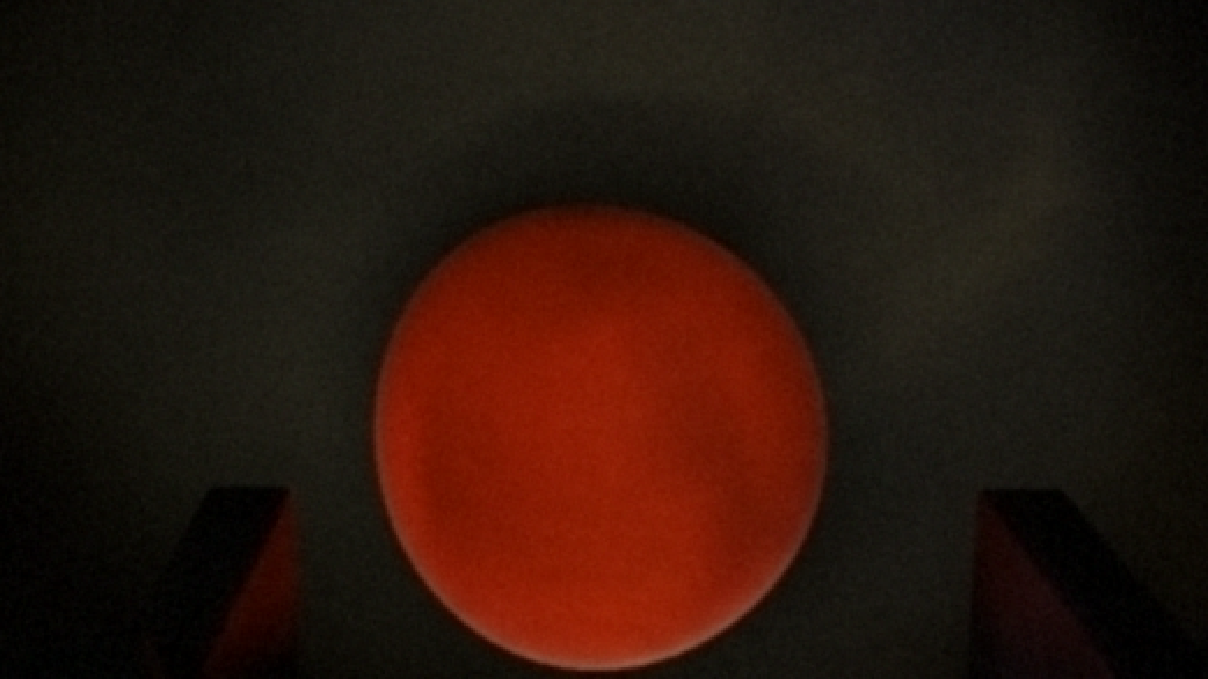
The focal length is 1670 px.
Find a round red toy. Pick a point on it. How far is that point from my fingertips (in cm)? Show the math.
Where the fingertips would meet: at (630, 574), depth ≈ 14.5 cm
Round red toy: at (610, 378), depth ≈ 15.0 cm
Ahead = object depth − fingertip depth = 15.0 − 14.5 = 0.5 cm
Right of the fingertips ≈ -0.2 cm
Down from the fingertips ≈ -1.6 cm
Total distance = √(ahead² + right² + down²) = √(0.5² + (-0.2)² + (-1.6)²) = 1.7 cm
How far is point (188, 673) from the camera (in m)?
0.10
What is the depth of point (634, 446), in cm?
14.7
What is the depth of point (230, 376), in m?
0.18
